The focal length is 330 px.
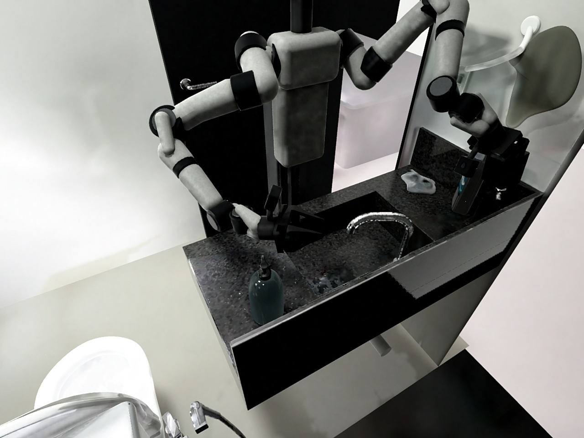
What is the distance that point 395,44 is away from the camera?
924 mm

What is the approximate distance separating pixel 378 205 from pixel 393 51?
48.3 centimetres

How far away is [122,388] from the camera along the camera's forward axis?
4.173 ft

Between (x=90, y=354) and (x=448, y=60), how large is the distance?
1.44 m

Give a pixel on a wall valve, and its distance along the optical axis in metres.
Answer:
(174,430), 0.694 metres

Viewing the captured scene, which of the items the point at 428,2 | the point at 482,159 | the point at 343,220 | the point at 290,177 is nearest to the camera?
the point at 428,2

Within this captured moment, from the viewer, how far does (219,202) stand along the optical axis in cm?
82.5

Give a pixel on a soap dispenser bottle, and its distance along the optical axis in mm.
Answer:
[267, 310], 722 mm

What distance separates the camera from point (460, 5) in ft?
2.52

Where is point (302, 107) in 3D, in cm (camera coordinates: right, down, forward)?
(3.3, -34.6, 103.3)

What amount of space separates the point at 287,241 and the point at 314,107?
0.52 meters

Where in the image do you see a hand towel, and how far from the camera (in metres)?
(538,88), 0.799 metres

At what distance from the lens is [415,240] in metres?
1.05

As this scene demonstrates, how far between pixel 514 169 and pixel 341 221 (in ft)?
1.72

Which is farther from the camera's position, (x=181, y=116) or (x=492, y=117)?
(x=181, y=116)

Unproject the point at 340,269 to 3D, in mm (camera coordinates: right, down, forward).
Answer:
(150, 157, 1035)

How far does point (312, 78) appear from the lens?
3.132ft

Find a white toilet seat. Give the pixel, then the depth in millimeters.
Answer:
(70, 398), 662 millimeters

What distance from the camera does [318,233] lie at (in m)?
0.72

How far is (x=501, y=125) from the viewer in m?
0.75

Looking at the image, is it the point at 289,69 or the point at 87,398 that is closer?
the point at 87,398
